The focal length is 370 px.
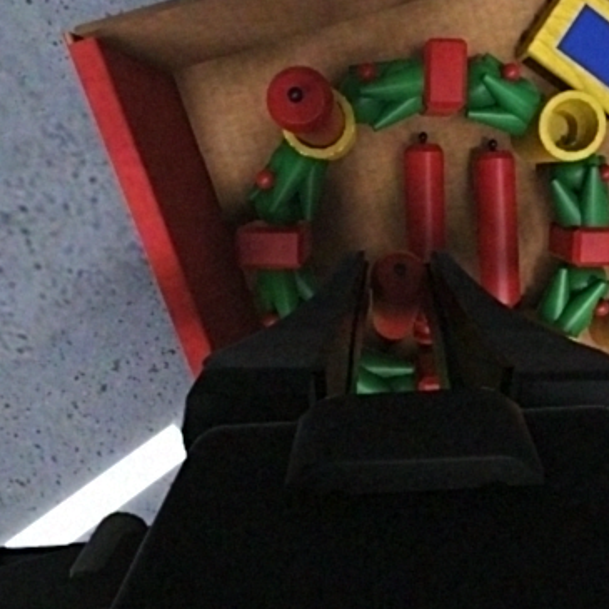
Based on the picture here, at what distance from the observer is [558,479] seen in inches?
1.14

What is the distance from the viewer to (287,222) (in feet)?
0.459

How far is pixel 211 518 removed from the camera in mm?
35

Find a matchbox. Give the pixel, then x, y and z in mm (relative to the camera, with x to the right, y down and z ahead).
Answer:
(594, 42), at (108, -97, 95)

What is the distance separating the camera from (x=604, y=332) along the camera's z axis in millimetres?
140

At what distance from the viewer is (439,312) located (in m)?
0.095

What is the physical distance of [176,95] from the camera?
14.1 cm

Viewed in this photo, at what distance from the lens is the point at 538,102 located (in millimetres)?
102

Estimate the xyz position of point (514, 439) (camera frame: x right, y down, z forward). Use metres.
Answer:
(0.017, 0.009, 0.029)

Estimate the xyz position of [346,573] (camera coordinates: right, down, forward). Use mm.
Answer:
(4, 16, 29)

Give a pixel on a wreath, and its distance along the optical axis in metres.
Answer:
(276, 192), 0.129 metres

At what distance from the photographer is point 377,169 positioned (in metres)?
0.141

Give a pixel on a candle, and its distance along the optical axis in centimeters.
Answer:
[402, 292], 9.7 centimeters

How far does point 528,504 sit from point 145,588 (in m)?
0.026
